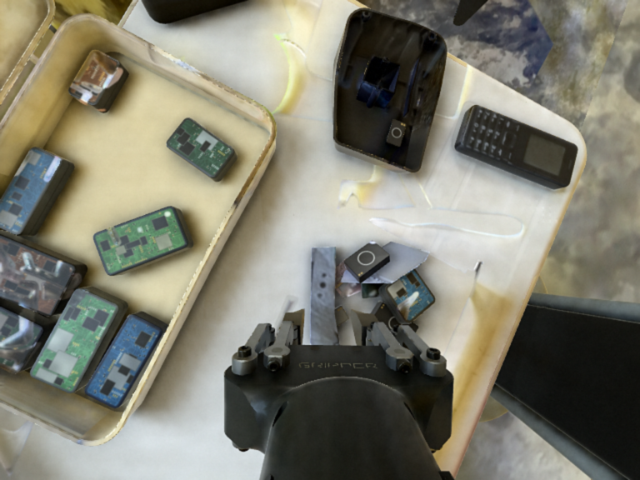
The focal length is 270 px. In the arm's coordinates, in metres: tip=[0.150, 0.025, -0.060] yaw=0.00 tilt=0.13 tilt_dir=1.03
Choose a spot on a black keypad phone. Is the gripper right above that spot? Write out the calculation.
Black keypad phone: pixel (496, 130)
Where the gripper would land: (325, 306)
Error right in the image: about 0.168 m
Error up in the image: about 0.172 m
Image right, in the arm's axes = (cos(yaw), sin(yaw)) = (cos(0.00), sin(0.00)) = (1.000, 0.000)
Image up, in the arm's axes = (-sin(yaw), cos(yaw)) = (0.000, 1.000)
Move = error right * image right + error up * image up = 0.168 * (1.000, 0.000) + 0.172 * (0.000, 1.000) = (0.168, 0.172) m
Target = tip + move = (0.150, 0.025) + (0.168, 0.172) = (0.318, 0.197) m
Distance to move = sqrt(0.168^2 + 0.172^2) = 0.240 m
Lined up (within 0.02 m)? 0.240 >= 0.02, so no
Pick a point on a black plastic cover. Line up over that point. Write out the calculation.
Black plastic cover: pixel (394, 52)
Where the gripper would land: (325, 306)
Error right in the image: about 0.064 m
Error up in the image: about 0.245 m
Image right, in the arm's axes = (cos(yaw), sin(yaw)) = (cos(0.00), sin(0.00)) = (1.000, 0.000)
Image up, in the arm's axes = (-sin(yaw), cos(yaw)) = (0.000, 1.000)
Move = error right * image right + error up * image up = 0.064 * (1.000, 0.000) + 0.245 * (0.000, 1.000) = (0.064, 0.245) m
Target = tip + move = (0.150, 0.025) + (0.064, 0.245) = (0.214, 0.270) m
Distance to move = sqrt(0.064^2 + 0.245^2) = 0.253 m
Already lined up (within 0.02 m)? 0.253 >= 0.02, so no
